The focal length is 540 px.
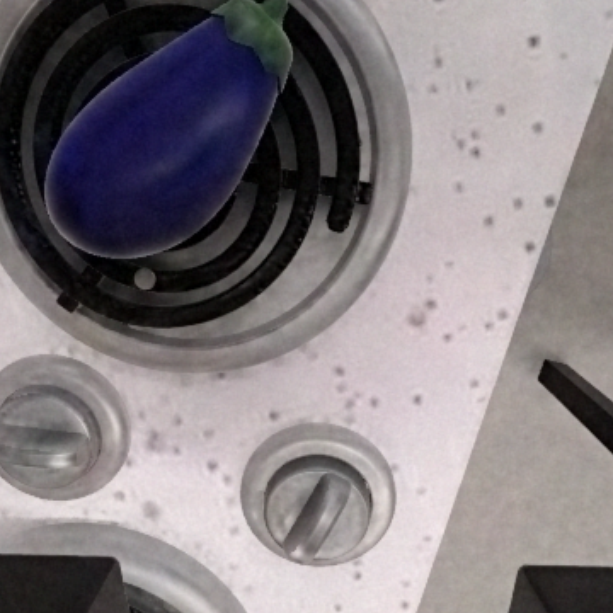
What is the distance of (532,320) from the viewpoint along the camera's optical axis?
0.805m

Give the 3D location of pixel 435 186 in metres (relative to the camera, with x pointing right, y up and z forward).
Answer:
(0.039, 0.037, 0.165)

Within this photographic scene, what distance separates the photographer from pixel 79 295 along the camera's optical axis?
0.156m

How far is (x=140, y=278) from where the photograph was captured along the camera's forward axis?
15.4 cm

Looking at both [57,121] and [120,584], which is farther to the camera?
[57,121]

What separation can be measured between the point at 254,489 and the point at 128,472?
4.6 centimetres

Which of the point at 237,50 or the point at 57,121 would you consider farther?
the point at 57,121

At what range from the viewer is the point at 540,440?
85.5cm

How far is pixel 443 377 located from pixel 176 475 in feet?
0.326

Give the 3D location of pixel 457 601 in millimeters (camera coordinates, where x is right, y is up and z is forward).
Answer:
(248, -488, 936)

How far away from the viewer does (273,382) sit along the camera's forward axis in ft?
0.601

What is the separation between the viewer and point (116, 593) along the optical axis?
0.047 metres

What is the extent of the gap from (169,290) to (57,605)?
120mm

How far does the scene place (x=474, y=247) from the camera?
0.559ft

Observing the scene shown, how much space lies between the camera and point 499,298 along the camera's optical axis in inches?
6.88

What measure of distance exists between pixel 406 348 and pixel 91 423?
4.22 inches
